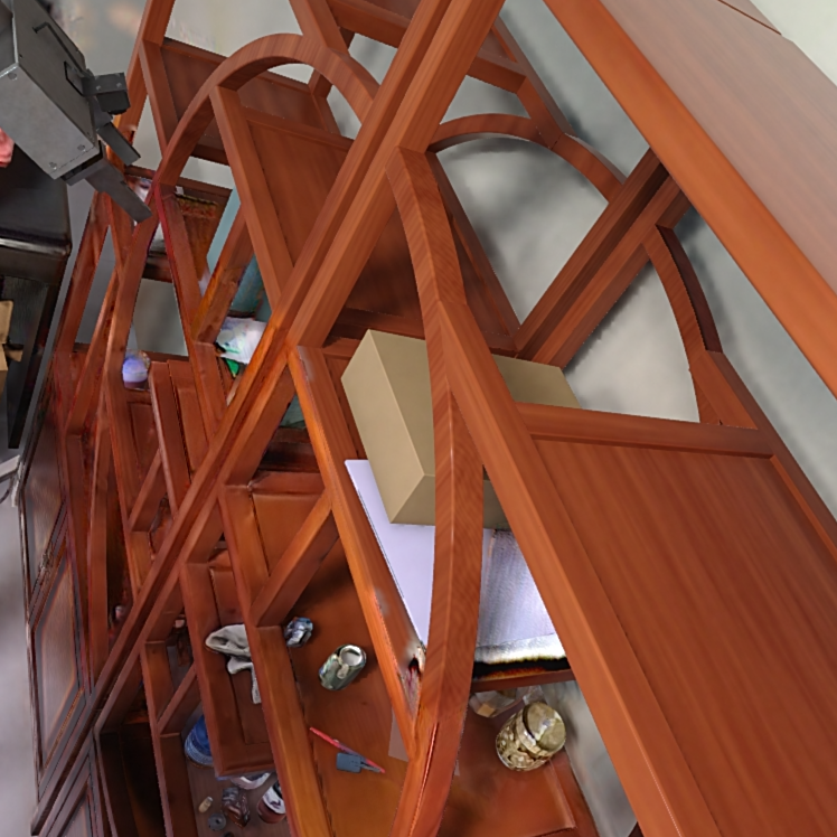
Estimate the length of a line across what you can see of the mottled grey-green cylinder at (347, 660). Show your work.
True span ~ 5.8 cm
Opposite edges: (325, 687), (360, 646)
Span in pixels = sqrt((360 - 325)**2 + (687 - 646)**2) = 54 px
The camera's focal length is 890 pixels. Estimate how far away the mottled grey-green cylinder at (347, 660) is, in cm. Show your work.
Distance = focal length * true span / span in pixels = 890 * 5.8 / 54 = 95.6 cm
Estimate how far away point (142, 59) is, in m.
1.50
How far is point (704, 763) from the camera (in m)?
0.53
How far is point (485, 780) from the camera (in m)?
0.99
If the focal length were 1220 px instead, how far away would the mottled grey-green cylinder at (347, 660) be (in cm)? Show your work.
Distance = focal length * true span / span in pixels = 1220 * 5.8 / 54 = 131.0 cm
